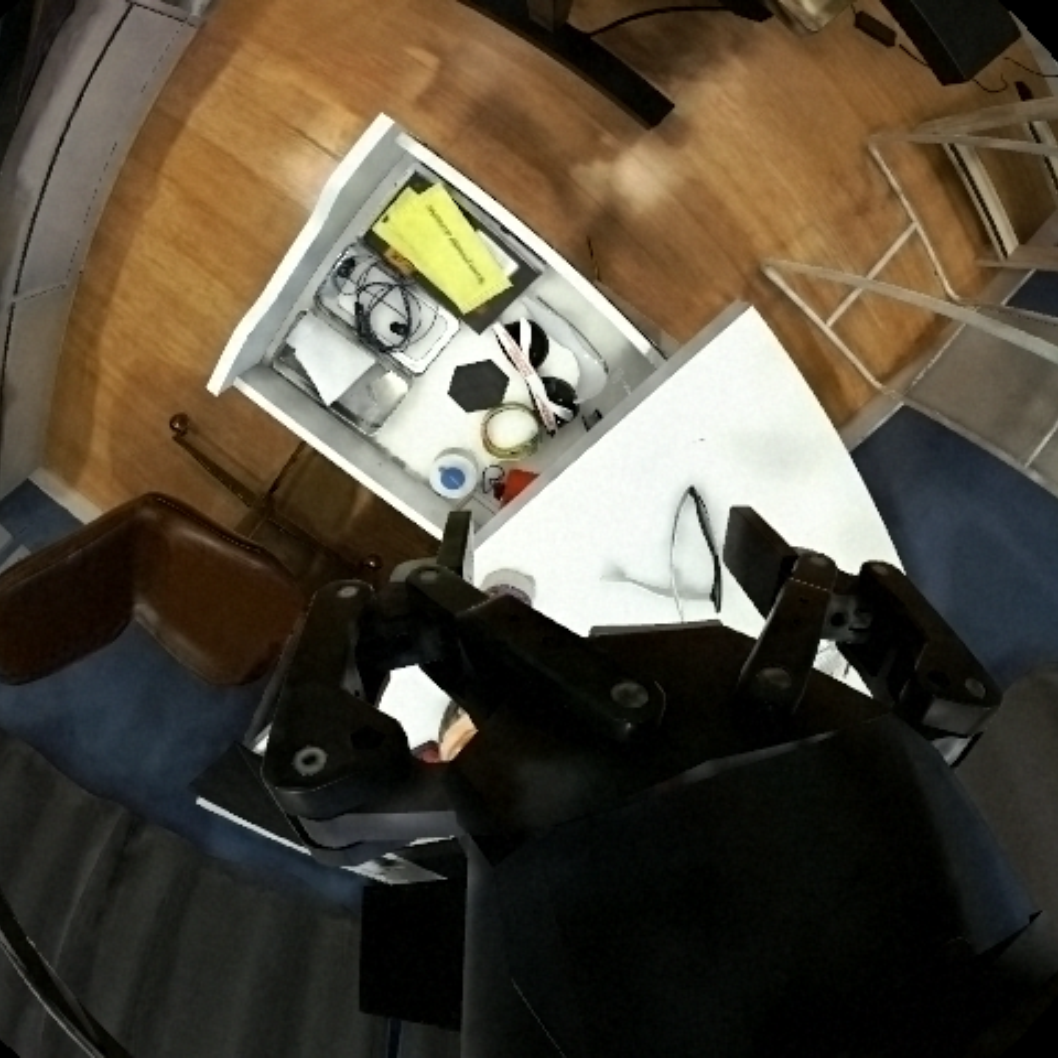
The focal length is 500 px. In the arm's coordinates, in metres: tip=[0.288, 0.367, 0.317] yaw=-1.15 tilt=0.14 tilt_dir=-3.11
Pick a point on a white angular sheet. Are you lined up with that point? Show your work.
White angular sheet: pixel (333, 375)
Where the gripper would land: (555, 324)
Gap right in the picture ≈ -0.241 m
Gap up in the picture ≈ -0.050 m
Picture right, in the arm's axes = (cos(yaw), sin(yaw)) = (cos(-1.15), sin(-1.15)) = (0.408, -0.913)
Picture up, in the arm's axes = (-sin(yaw), cos(yaw)) = (0.913, 0.408)
Move = gap right * picture right + gap up * picture up = -0.241 * (0.408, -0.913) + (-0.050) * (0.913, 0.408) = (-0.144, 0.200) m
Target = tip + move = (0.288, 0.367) + (-0.144, 0.200) = (0.144, 0.567) m
Distance to move = sqrt((-0.144)^2 + 0.200^2) = 0.246 m
Lined up (within 0.02 m)? 0.246 >= 0.02, so no
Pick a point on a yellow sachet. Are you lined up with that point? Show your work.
Yellow sachet: pixel (470, 267)
Where the gripper would land: (555, 324)
Gap right in the picture ≈ -0.083 m
Gap up in the picture ≈ 0.057 m
Picture right, in the arm's axes = (cos(yaw), sin(yaw)) = (cos(-1.15), sin(-1.15)) = (0.408, -0.913)
Picture up, in the arm's axes = (-sin(yaw), cos(yaw)) = (0.913, 0.408)
Move = gap right * picture right + gap up * picture up = -0.083 * (0.408, -0.913) + 0.057 * (0.913, 0.408) = (0.018, 0.099) m
Target = tip + move = (0.288, 0.367) + (0.018, 0.099) = (0.306, 0.466) m
Distance to move = sqrt(0.018^2 + 0.099^2) = 0.101 m
Lined up (within 0.02 m)? 0.101 >= 0.02, so no
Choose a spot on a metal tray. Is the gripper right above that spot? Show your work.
Metal tray: pixel (433, 342)
Where the gripper would land: (555, 324)
Gap right in the picture ≈ -0.129 m
Gap up in the picture ≈ -0.023 m
Picture right, in the arm's axes = (cos(yaw), sin(yaw)) = (cos(-1.15), sin(-1.15)) = (0.408, -0.913)
Picture up, in the arm's axes = (-sin(yaw), cos(yaw)) = (0.913, 0.408)
Move = gap right * picture right + gap up * picture up = -0.129 * (0.408, -0.913) + (-0.023) * (0.913, 0.408) = (-0.074, 0.108) m
Target = tip + move = (0.288, 0.367) + (-0.074, 0.108) = (0.214, 0.475) m
Distance to move = sqrt((-0.074)^2 + 0.108^2) = 0.131 m
Lined up (within 0.02 m)? 0.131 >= 0.02, so no
